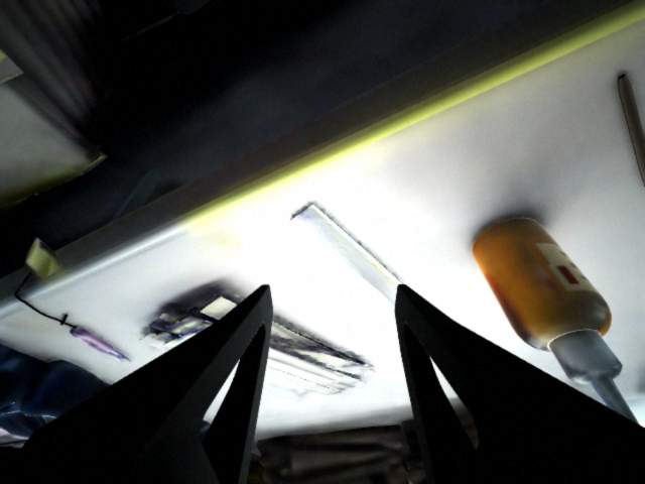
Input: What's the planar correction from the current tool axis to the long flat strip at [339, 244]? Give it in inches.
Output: right: 0.4 inches and down: 3.0 inches
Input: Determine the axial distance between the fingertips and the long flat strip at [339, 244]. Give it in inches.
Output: ~6.4 inches
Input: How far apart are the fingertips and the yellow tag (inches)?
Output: ~14.7 inches
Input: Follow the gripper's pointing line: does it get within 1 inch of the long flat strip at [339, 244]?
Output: no
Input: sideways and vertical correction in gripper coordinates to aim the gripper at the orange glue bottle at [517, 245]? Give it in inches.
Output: right: 6.4 inches and down: 2.2 inches
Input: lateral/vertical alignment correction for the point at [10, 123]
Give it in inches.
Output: left: 13.2 inches and up: 1.0 inches
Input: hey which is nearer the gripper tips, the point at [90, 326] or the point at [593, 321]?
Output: the point at [593, 321]
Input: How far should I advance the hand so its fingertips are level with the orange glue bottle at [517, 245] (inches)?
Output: ~5.1 inches
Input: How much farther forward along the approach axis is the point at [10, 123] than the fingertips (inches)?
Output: ~9.2 inches
